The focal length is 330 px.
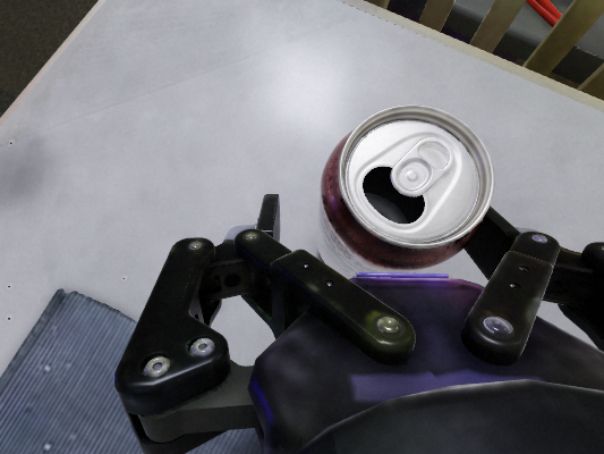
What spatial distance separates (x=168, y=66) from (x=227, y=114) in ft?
0.232

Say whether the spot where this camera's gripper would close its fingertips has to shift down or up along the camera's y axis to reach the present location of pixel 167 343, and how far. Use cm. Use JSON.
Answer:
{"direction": "down", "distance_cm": 4.0}

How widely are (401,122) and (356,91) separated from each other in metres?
0.154

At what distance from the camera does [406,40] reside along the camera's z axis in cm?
27.6

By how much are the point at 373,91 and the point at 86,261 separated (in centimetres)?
25.6

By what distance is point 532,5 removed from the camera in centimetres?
64.0

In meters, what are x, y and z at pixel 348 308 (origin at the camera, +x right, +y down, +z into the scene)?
(0.011, 0.019, 0.078)

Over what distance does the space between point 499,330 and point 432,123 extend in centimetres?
8.5

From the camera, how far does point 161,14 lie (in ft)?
0.947

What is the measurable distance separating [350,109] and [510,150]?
0.123m

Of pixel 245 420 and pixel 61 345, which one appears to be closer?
pixel 245 420

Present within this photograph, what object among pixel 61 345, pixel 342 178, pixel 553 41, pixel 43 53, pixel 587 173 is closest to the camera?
pixel 342 178

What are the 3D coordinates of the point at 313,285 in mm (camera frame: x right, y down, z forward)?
(3, 15, 85)

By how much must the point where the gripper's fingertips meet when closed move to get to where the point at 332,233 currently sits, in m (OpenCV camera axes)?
(-0.018, 0.017, -0.021)

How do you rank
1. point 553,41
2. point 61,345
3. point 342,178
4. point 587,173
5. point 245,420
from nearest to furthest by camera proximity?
point 245,420, point 342,178, point 61,345, point 587,173, point 553,41

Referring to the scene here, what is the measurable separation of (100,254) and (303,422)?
23.3 centimetres

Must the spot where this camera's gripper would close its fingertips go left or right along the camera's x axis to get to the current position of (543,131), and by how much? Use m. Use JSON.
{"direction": "right", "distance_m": 0.150}

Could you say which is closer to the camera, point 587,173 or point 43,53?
point 587,173

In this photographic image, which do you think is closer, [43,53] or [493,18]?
[493,18]

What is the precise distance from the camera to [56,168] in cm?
25.6

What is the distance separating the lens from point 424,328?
81mm

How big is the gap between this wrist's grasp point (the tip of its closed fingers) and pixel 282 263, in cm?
8.9

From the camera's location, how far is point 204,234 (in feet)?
0.792

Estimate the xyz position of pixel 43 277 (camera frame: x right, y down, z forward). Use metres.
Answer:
(-0.191, 0.037, 0.236)

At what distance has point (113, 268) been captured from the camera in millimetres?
237

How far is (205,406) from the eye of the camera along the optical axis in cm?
7.0

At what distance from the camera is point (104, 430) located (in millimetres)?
210
